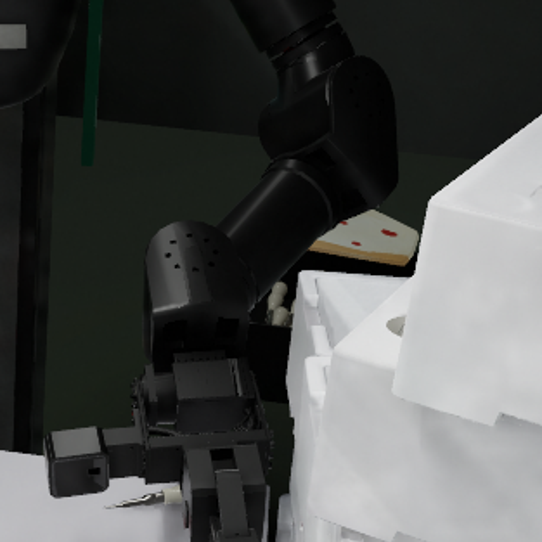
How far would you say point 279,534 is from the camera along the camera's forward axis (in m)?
1.16

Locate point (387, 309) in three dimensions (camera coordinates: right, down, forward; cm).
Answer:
(6.7, 2.3, 77.2)

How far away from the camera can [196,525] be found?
36.75 inches

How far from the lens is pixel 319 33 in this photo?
4.050 feet

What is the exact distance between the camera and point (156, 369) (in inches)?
41.46

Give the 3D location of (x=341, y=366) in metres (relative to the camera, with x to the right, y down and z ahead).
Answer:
(0.038, 0.052, 0.711)

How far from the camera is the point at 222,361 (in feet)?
3.41

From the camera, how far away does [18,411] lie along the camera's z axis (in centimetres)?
164.4

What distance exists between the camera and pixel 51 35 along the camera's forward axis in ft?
4.14

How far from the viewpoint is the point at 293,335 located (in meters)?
1.12

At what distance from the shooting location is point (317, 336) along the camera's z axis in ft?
3.28

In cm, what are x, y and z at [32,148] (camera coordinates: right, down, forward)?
(-28.0, -14.5, 151.2)
